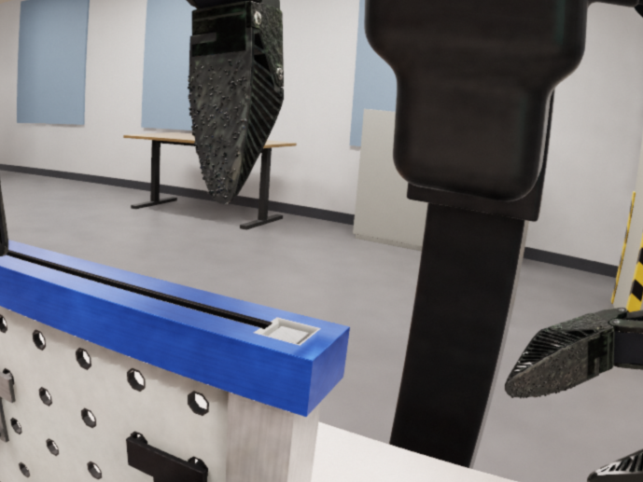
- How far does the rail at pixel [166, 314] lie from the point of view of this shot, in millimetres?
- ~147 millimetres
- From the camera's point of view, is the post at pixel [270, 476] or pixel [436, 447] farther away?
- pixel [436, 447]
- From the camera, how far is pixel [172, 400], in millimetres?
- ~165 millimetres
